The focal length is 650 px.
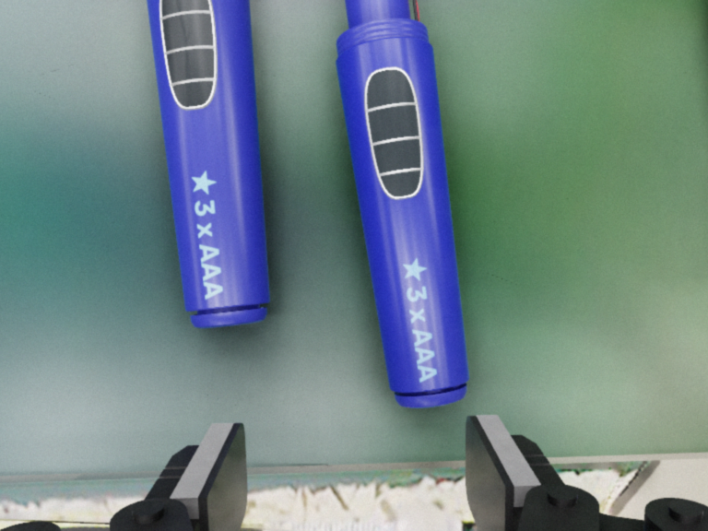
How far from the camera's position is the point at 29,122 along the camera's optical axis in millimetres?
270

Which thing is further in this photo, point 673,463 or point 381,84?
point 673,463

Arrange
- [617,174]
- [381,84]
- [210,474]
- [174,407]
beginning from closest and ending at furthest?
1. [210,474]
2. [381,84]
3. [174,407]
4. [617,174]

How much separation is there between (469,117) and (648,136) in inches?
3.35

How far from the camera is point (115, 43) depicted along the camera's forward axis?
276mm

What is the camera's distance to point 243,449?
151 mm

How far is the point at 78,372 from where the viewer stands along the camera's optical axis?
0.26 meters

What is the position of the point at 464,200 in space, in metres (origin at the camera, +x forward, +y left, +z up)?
(0.284, -0.049, 0.029)

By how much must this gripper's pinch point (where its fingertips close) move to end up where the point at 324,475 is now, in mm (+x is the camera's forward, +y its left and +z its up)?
(109, 13, -38)

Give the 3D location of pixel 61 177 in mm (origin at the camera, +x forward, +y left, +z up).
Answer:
(270, 120, 36)

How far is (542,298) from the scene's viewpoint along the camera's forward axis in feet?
0.93

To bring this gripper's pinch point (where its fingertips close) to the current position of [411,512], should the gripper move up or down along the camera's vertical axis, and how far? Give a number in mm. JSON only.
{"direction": "down", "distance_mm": 54}

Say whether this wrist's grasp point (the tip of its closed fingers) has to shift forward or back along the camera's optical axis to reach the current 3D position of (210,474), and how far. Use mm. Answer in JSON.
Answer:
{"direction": "back", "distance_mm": 26}

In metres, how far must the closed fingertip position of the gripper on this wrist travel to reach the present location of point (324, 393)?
0.12

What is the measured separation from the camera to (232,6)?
24.7cm

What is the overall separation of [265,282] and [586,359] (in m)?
0.15

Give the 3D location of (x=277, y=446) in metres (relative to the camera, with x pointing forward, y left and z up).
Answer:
(0.269, 0.032, -0.075)

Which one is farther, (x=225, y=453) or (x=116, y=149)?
(x=116, y=149)

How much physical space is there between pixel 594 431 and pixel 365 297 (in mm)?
118

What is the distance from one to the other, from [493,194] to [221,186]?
4.72 inches

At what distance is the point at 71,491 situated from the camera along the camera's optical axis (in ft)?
0.82

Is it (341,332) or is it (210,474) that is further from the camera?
(341,332)

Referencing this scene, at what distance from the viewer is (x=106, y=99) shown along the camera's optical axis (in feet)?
0.90

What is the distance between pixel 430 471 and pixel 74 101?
21.1cm

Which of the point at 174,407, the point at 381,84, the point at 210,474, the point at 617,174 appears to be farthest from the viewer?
the point at 617,174

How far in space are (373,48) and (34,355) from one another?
180mm

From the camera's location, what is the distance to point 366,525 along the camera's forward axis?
0.848ft
